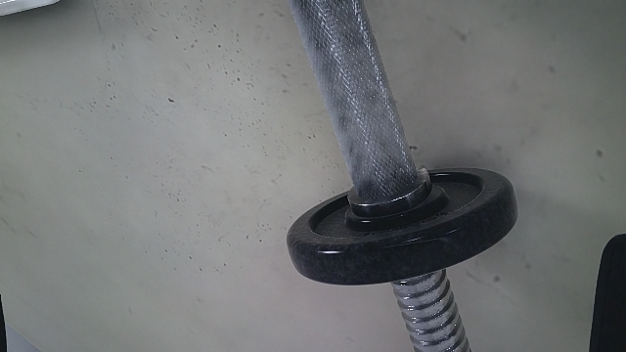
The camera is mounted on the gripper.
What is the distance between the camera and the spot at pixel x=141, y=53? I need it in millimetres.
334 millimetres.
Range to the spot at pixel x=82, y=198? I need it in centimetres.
42.4 centimetres.
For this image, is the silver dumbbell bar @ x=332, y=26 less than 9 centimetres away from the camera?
No.
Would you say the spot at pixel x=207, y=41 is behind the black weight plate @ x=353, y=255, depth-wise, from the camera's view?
Yes.
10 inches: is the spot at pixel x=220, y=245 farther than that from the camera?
Yes.
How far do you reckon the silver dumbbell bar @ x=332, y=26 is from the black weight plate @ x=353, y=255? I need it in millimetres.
79 millimetres.
